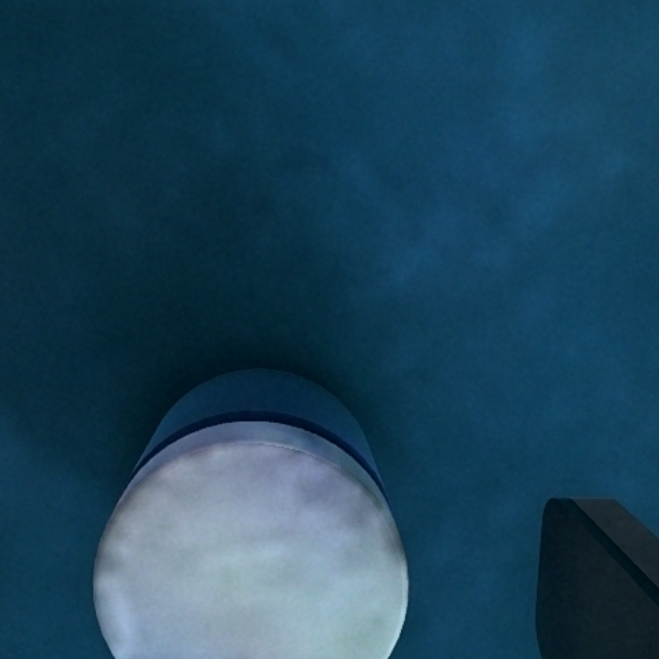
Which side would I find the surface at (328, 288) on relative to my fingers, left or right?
The answer is right.
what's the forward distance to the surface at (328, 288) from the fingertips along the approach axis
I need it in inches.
Roughly 1.3 in.
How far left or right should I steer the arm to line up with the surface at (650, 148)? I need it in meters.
Should be 0.061 m right.
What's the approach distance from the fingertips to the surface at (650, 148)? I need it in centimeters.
3.4 cm from the fingertips.
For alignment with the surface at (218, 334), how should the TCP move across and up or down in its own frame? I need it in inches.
It's 0.3 in left and 0.9 in up in the gripper's frame.
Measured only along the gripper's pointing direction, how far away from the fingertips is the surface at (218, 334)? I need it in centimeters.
The surface at (218, 334) is 3.4 cm ahead.
